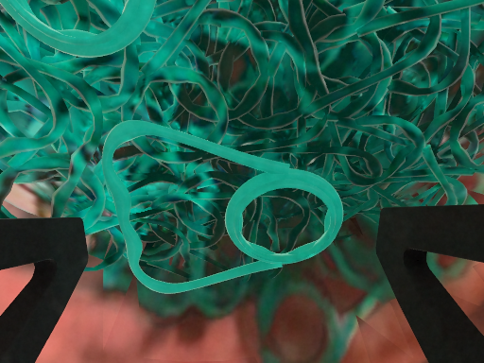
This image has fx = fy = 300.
Which one, up or down in the camera frame, makes the tool point straight at the spot at (384, 332)?
Down
What forward advance puts the fingertips level with the spot at (384, 332)?
Around 31 mm
Moving forward 70 mm along where it's aimed, does the hand stay short of the spot at (233, 1)? (Y/N)
N
gripper has to go right for the spot at (271, 216)? (Y/N)
Y
Sighting down the gripper, is the spot at (233, 1) within 29 mm of that line? (Y/N)
N
Side of the spot at (384, 332) with respect to the end effector: left or right?
Right
Forward distance along the gripper's axis, fingertips to the spot at (271, 216)?
Around 41 mm
